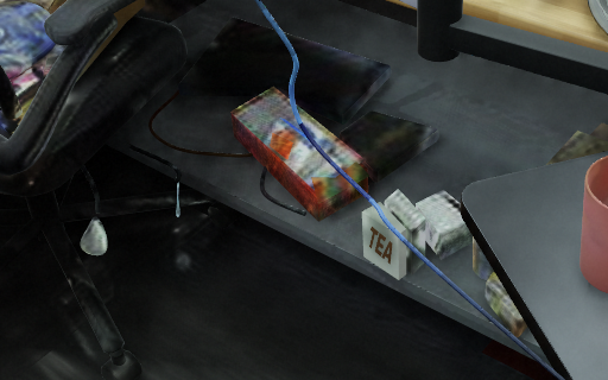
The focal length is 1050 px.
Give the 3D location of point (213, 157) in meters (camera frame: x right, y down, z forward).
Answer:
(-0.174, -0.063, 2.010)

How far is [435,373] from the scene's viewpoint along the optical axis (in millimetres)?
1748

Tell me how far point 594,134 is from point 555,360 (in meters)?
1.086

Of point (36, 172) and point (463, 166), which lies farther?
point (463, 166)

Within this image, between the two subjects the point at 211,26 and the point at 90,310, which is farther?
the point at 211,26

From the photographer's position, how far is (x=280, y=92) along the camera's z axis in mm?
2131

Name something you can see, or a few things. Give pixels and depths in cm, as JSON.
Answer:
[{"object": "dark box", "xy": [378, 139], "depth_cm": 196.9}]

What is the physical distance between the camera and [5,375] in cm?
180.8

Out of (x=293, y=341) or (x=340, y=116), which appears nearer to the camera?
(x=293, y=341)

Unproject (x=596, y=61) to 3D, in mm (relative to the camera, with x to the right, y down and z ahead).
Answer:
(142, -63, 509)

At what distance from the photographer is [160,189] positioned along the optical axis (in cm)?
217.8

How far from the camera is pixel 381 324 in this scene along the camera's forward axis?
184.1 cm

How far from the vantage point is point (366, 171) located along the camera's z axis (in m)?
1.860

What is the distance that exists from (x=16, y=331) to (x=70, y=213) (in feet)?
0.769

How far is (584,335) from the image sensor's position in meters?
0.786

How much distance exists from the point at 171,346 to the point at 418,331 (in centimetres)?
43.3

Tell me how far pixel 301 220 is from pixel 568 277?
1.040 meters

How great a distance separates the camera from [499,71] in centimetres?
217.1
